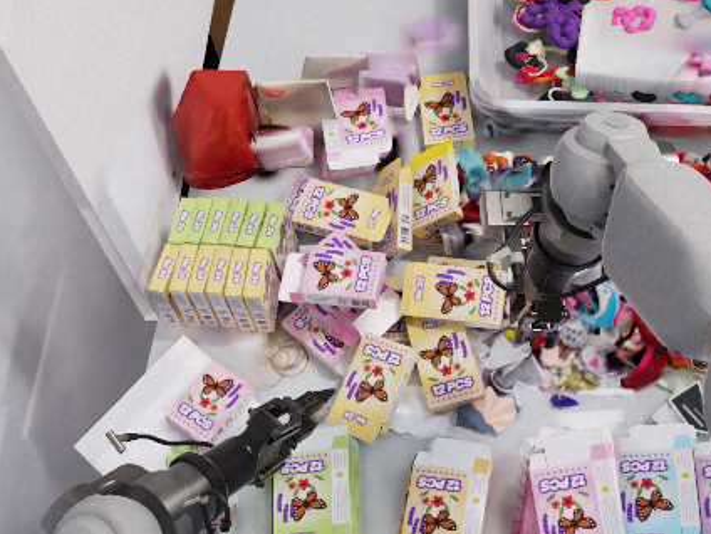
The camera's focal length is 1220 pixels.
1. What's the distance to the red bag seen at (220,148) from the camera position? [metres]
1.55
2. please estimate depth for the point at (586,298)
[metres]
1.41
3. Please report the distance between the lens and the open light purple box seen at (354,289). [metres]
1.41
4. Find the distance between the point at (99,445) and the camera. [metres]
1.46
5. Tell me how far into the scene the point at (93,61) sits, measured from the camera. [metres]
1.32
